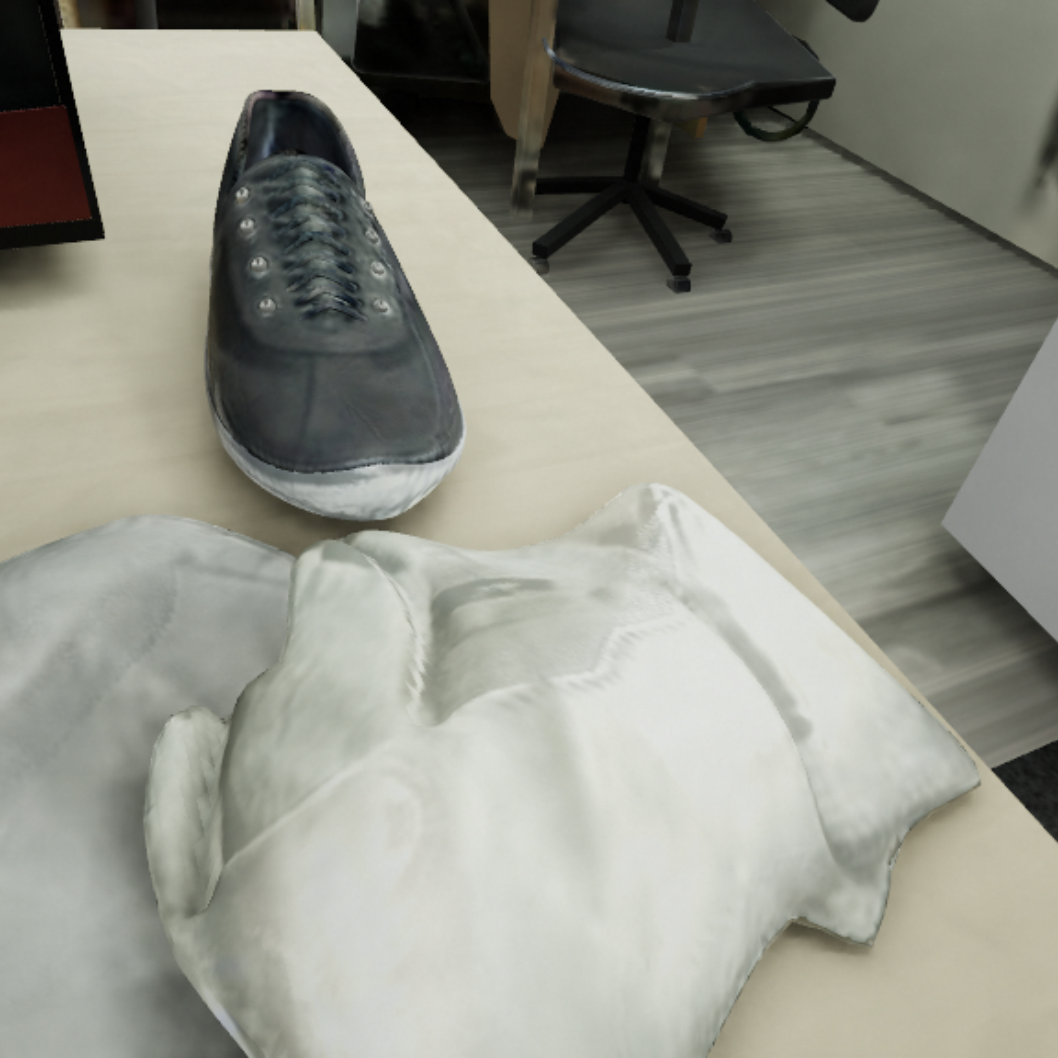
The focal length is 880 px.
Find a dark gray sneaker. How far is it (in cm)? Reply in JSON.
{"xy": [281, 390], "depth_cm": 27.7}
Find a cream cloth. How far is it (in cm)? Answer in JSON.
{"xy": [436, 785], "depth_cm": 14.6}
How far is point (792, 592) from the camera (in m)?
0.270
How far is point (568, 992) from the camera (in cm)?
13.3
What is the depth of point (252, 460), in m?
0.272
